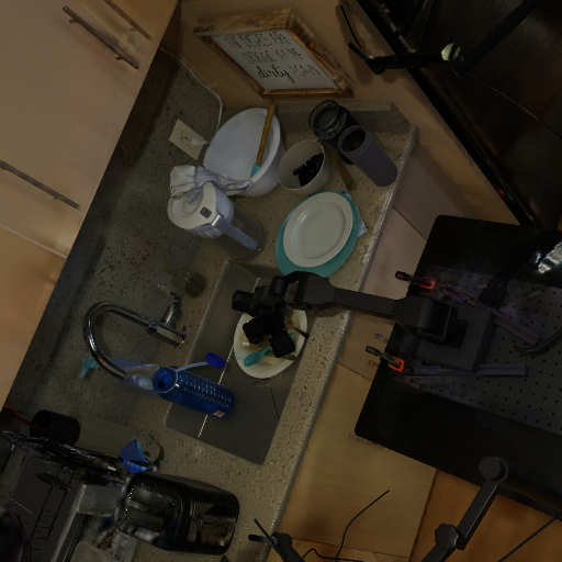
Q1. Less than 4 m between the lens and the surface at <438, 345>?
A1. Yes.

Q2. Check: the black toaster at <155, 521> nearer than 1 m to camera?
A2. No.

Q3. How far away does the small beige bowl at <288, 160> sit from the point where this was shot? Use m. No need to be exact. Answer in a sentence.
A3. Its depth is about 2.0 m.

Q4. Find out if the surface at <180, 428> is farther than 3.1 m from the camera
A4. No.

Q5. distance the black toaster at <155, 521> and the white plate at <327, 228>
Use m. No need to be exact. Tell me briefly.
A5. Roughly 0.9 m.

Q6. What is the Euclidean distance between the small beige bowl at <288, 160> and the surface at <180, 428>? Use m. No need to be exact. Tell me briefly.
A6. Roughly 0.8 m.

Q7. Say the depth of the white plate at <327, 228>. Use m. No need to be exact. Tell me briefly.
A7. Depth: 1.9 m.

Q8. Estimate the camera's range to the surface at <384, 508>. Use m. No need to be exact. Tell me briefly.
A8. Somewhere near 2.1 m.

